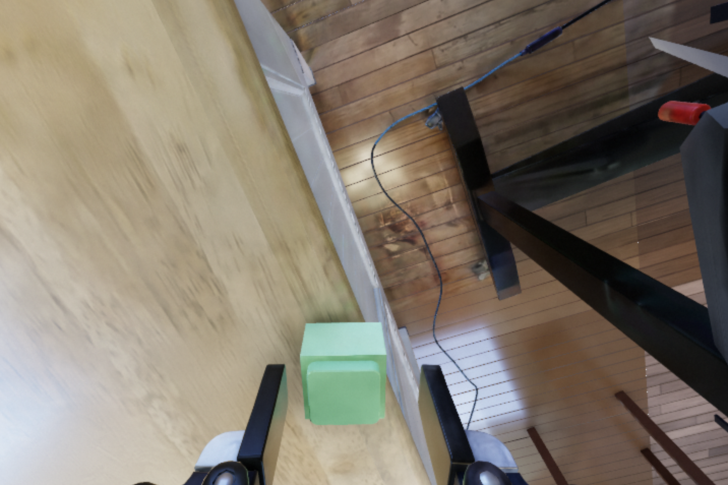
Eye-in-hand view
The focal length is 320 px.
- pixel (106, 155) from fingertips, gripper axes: 86 mm to the left, 87 mm up, 11 mm forward
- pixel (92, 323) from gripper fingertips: 112 mm
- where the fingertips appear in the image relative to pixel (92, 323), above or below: Below
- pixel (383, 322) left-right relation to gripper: Right
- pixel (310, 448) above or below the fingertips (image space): Below
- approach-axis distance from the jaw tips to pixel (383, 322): 352 mm
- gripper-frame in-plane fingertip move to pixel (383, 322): 61 mm to the right, 232 mm down
